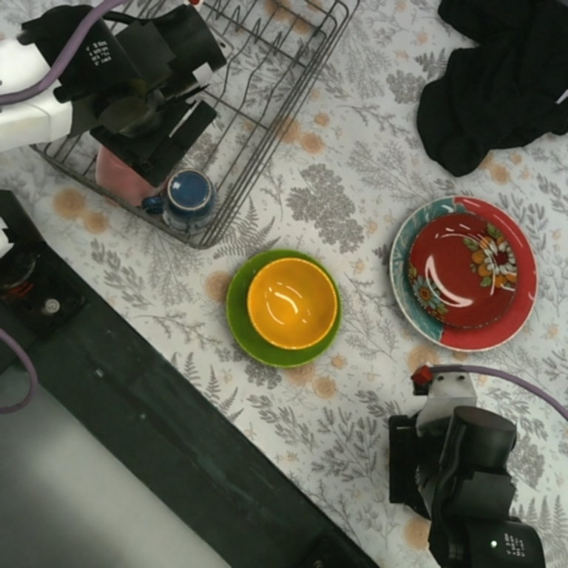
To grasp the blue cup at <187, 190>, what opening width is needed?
Around 71 mm across.

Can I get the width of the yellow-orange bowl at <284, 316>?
Best guess: 111 mm.

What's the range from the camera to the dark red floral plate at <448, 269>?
The dark red floral plate at <448, 269> sits about 916 mm away.

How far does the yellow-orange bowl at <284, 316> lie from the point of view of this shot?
853 mm or so.

